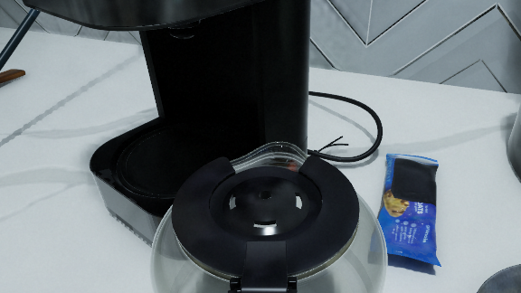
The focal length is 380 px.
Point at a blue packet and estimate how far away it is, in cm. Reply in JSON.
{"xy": [403, 228], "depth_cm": 28.9}
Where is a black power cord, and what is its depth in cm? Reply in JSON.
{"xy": [378, 121], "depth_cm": 38.4}
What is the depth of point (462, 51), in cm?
49.4
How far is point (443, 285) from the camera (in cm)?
26.2
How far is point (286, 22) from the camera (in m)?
0.252
